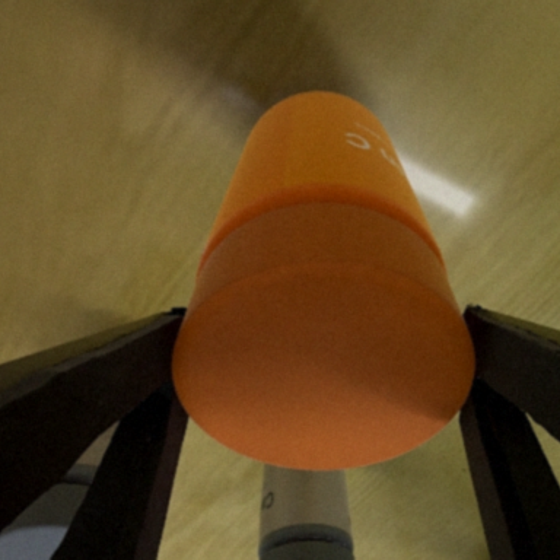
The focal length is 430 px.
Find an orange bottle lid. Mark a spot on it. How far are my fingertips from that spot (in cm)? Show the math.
Where the fingertips would meet: pixel (323, 338), depth: about 8.0 cm
Orange bottle lid: pixel (309, 360), depth: about 6.6 cm
Forward = object depth - fingertip depth = 6.6 - 8.0 = -1.4 cm
Right of the fingertips: about -0.2 cm
Down from the fingertips: about 0.2 cm
Straight-line distance = sqrt(forward^2 + right^2 + down^2) = sqrt((-1.4)^2 + (-0.2)^2 + 0.2^2) = 1.4 cm
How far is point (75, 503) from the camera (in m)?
0.160
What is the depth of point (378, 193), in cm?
7.6
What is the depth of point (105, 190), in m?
0.183
